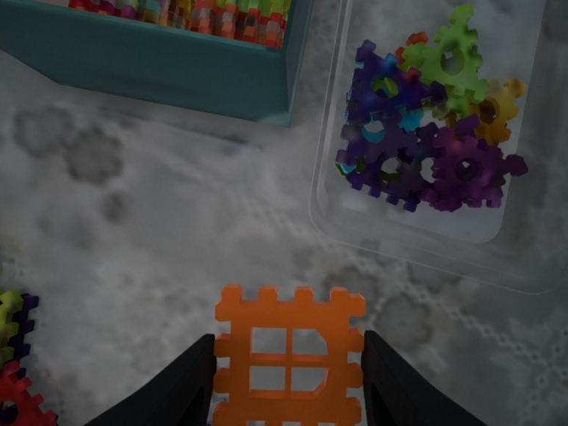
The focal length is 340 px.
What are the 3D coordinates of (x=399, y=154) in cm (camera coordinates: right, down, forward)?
(7.2, -3.6, 20.3)

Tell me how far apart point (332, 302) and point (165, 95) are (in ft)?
0.549

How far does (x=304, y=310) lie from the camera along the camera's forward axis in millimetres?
103

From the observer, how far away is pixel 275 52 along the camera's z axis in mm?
127

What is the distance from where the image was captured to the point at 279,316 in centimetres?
10.4

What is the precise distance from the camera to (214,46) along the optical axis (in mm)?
132

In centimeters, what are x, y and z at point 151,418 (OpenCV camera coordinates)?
(-2.4, 3.8, 6.4)

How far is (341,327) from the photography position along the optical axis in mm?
103

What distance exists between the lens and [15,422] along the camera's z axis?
20.5 centimetres

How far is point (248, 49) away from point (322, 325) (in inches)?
4.08

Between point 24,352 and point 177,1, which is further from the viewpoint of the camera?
point 24,352

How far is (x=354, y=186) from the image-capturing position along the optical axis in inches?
8.00

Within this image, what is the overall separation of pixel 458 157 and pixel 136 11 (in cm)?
19.3

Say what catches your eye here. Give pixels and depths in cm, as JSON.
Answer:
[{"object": "teal box", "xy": [213, 87], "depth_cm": 17.7}]

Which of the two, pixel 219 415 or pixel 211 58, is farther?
pixel 211 58

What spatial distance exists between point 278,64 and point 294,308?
0.313ft

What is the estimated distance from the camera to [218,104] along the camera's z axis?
0.667 ft
